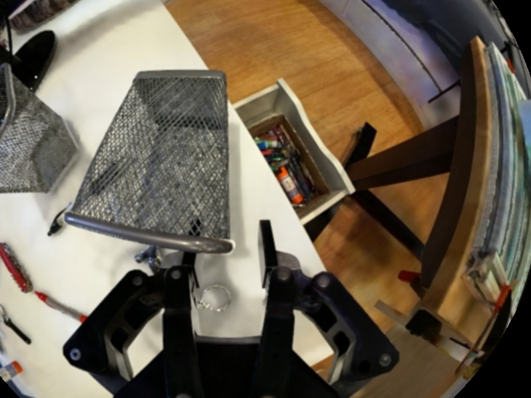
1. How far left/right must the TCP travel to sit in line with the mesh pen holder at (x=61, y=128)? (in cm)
Something like 18.0 cm to the left.
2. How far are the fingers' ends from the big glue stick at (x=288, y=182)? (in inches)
The fingertips are 15.6 in from the big glue stick at (x=288, y=182).
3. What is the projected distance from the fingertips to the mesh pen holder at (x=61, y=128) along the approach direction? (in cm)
About 6.9 cm.
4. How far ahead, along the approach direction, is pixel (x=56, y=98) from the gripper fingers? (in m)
About 0.124 m, forward only.
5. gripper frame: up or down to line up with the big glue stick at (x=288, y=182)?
In the gripper's frame, pointing straight at the big glue stick at (x=288, y=182) requires the gripper to move down.
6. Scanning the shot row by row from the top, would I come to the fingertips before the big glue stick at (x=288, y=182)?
No.
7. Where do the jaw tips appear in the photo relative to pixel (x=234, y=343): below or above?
In the photo, the jaw tips are above pixel (x=234, y=343).
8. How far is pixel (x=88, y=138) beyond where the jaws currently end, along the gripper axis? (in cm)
About 8.5 cm, forward only.
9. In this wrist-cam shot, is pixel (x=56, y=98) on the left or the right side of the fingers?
Hmm, left.
